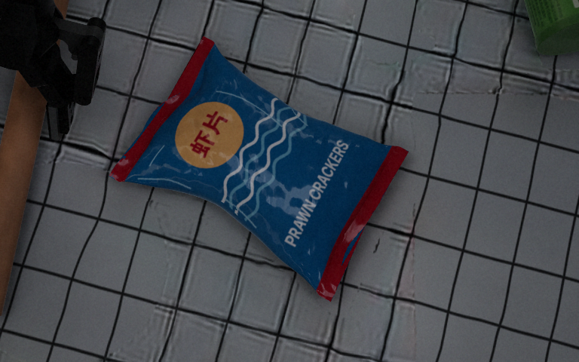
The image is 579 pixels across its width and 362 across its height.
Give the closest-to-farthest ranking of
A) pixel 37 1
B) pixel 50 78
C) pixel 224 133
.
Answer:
pixel 37 1 < pixel 50 78 < pixel 224 133

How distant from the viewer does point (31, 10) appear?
612 mm

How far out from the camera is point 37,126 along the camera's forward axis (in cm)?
80.3

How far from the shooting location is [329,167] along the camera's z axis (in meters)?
0.78

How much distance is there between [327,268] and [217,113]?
0.13m

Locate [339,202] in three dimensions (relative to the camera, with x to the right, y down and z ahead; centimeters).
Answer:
(3.5, 1.5, 78.3)

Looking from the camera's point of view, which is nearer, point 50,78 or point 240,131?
point 50,78

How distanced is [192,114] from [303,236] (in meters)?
0.12

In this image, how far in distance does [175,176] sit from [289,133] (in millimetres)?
86

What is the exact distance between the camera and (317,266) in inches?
30.67

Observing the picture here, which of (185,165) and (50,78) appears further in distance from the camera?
(185,165)

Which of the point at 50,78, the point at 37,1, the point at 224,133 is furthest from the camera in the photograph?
the point at 224,133

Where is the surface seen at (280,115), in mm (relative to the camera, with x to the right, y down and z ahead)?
(-7, -46, 784)

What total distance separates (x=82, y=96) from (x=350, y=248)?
0.708ft

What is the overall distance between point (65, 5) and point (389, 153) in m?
0.26

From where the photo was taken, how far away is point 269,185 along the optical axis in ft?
2.52

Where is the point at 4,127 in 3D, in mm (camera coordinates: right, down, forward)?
(-206, -38, 803)

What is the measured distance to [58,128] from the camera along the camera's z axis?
764 millimetres

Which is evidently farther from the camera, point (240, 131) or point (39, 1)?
point (240, 131)

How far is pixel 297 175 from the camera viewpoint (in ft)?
2.53

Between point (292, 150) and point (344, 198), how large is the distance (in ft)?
0.17

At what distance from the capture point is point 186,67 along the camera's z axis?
0.81 m

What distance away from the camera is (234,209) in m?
0.78
